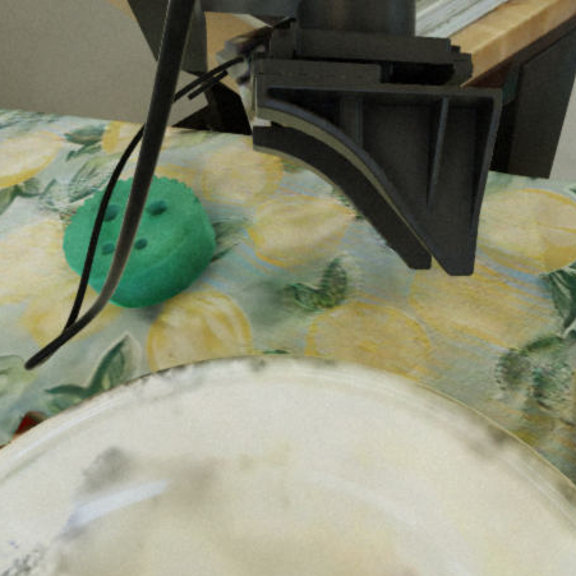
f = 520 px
<question>Farther one, the point at (x=353, y=477) or the point at (x=150, y=175)?</question>
<answer>the point at (x=353, y=477)</answer>
<question>Give the 3D distance separating the point at (x=353, y=477) and the point at (x=396, y=88). (in mm)</question>
<answer>around 170 millimetres</answer>
<question>I need to know which of the point at (x=344, y=295) and the point at (x=396, y=88) is farther from the camera.</question>
<answer>the point at (x=344, y=295)</answer>
<question>Check whether the point at (x=28, y=247) lies at a greater depth than the point at (x=79, y=497). Answer yes or no.</question>
<answer>yes</answer>
<question>Find the depth of the point at (x=10, y=420). (in mm)</question>
<answer>around 335 millimetres</answer>
<question>Please compute the straight-line distance between the point at (x=150, y=175) and the point at (x=344, y=295). (in mm)</question>
<answer>around 227 millimetres</answer>
